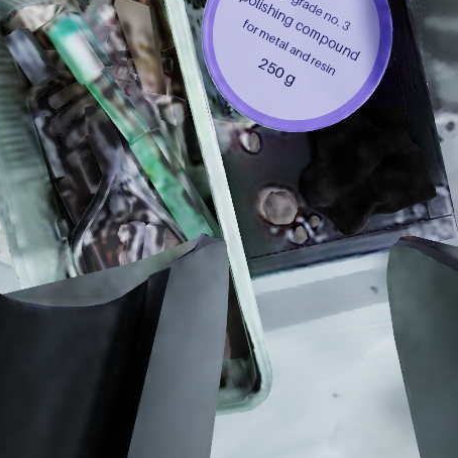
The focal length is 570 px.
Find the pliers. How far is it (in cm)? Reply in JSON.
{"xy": [98, 128], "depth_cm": 34.4}
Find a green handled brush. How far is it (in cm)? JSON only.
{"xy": [191, 219], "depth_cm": 34.2}
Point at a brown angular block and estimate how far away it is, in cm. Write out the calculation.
Position in the image: (142, 39)
Edge pixels: (131, 0), (164, 94)
Apparent span = √((164 - 131)² + (94 - 0)²) = 100 px
Physical span ≈ 5.6 cm
Distance = focal length × physical span / apparent span = 570 × 5.6 / 100 = 31.9 cm
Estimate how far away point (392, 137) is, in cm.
34.1
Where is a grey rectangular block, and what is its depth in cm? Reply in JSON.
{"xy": [23, 54], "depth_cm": 33.9}
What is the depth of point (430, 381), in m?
0.085
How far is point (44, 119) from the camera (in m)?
0.358
